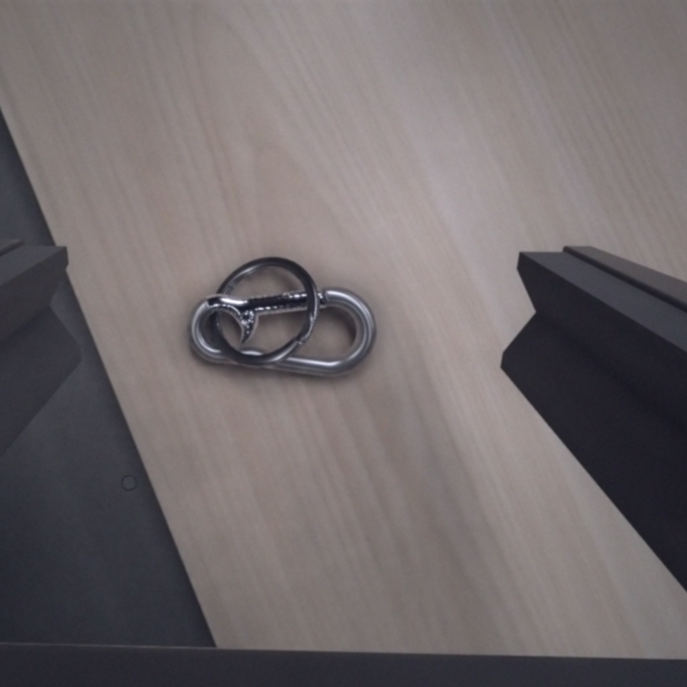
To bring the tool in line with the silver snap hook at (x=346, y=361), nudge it right.
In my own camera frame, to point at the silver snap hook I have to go down.
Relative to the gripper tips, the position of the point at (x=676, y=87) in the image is higher.
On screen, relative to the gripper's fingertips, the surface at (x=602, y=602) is lower.
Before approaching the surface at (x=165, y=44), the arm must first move 35 millimeters to the left and 49 millimeters up.
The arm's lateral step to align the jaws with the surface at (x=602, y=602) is 82 millimeters to the right.
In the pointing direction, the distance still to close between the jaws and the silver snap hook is 29 millimeters.
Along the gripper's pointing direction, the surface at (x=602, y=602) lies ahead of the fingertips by 9 millimeters.
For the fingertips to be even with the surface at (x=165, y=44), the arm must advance 72 millimeters.
